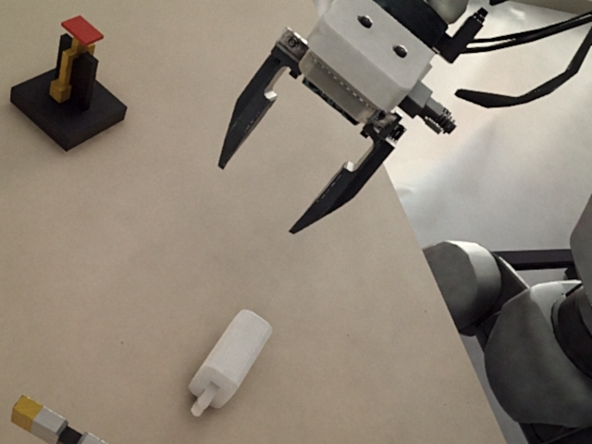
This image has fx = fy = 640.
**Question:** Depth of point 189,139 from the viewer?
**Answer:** roughly 0.497 meters

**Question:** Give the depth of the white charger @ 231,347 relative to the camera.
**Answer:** roughly 0.362 meters

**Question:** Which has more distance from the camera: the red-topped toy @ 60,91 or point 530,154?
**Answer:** point 530,154

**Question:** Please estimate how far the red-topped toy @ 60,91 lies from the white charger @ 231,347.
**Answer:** roughly 0.212 meters

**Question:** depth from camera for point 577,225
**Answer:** roughly 0.546 meters

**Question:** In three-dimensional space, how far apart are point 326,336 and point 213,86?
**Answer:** roughly 0.236 meters

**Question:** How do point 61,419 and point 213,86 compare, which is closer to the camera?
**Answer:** point 61,419

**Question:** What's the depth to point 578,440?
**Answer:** roughly 0.591 meters

